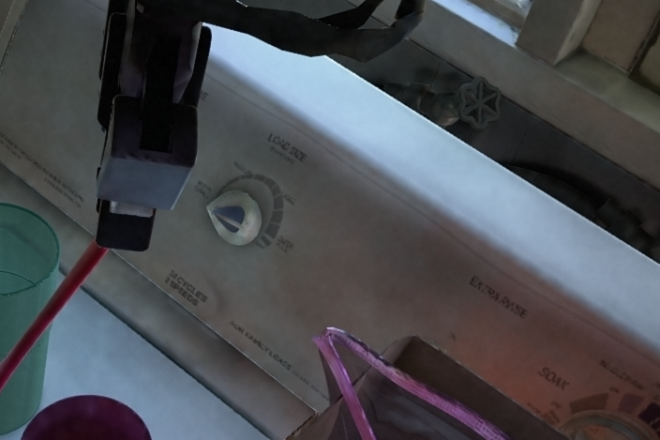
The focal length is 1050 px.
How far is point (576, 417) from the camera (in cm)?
63.7
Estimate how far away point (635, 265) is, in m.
0.661
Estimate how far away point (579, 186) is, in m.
0.852
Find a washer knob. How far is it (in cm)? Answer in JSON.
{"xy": [239, 226], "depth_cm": 73.1}
